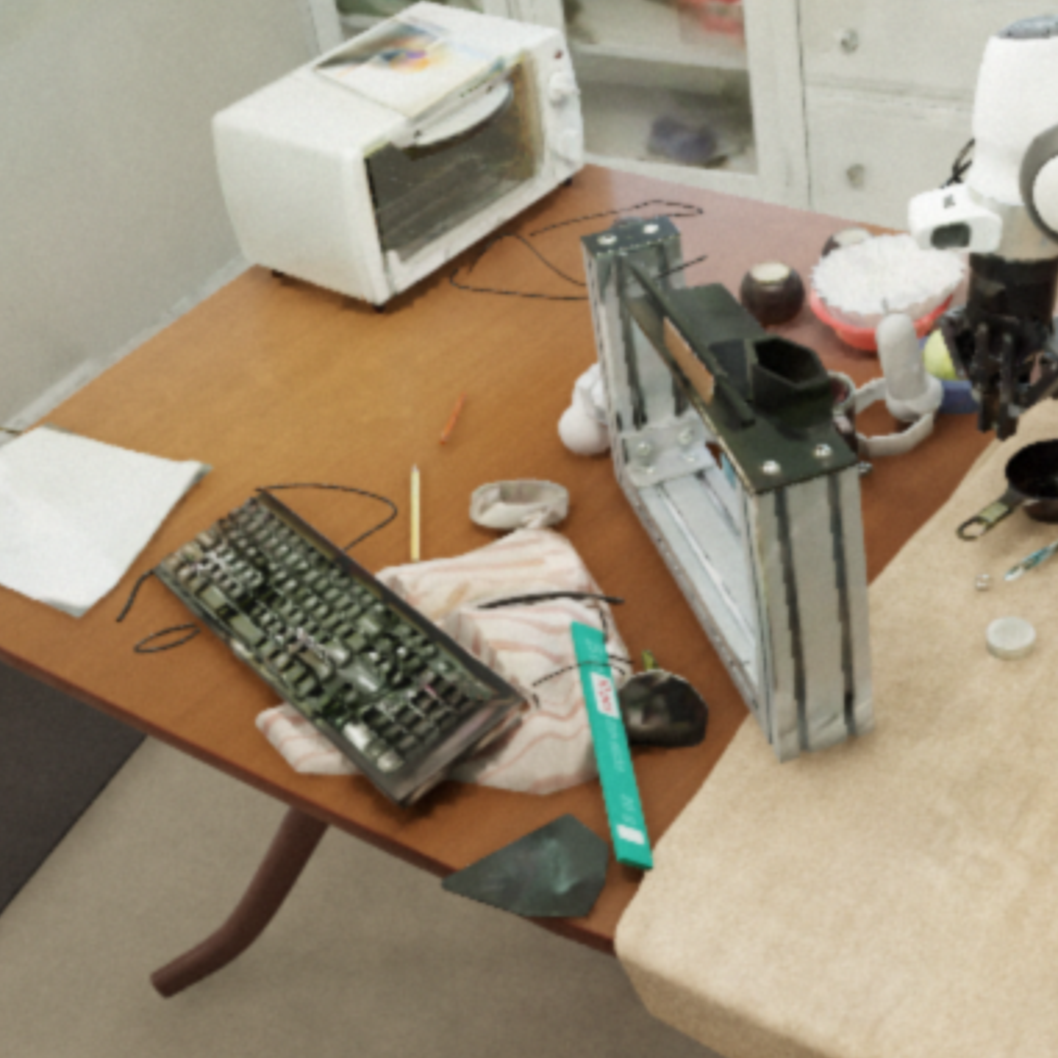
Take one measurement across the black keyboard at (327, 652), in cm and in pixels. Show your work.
Physical size ≈ 13.5 cm
Edge pixels: (284, 699), (388, 588)
Size in the image = √((388 - 284)² + (699 - 588)²) = 152 px
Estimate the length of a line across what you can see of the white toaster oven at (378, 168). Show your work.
Physical size ≈ 44.1 cm
Edge pixels: (238, 245), (571, 63)
Size in the image = √((571 - 238)² + (245 - 63)²) = 379 px
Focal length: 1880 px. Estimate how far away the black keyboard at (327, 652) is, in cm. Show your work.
Distance = focal length × physical size / size in the image = 1880 × 13.5 / 152 = 167.0 cm
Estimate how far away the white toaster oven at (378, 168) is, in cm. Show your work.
Distance = focal length × physical size / size in the image = 1880 × 44.1 / 379 = 218.8 cm
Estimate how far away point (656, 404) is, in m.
1.718
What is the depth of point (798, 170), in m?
3.467
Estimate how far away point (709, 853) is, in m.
1.405
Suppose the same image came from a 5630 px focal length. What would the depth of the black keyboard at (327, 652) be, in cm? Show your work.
Distance = focal length × physical size / size in the image = 5630 × 13.5 / 152 = 500.0 cm
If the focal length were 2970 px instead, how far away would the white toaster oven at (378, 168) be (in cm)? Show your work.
Distance = focal length × physical size / size in the image = 2970 × 44.1 / 379 = 345.6 cm
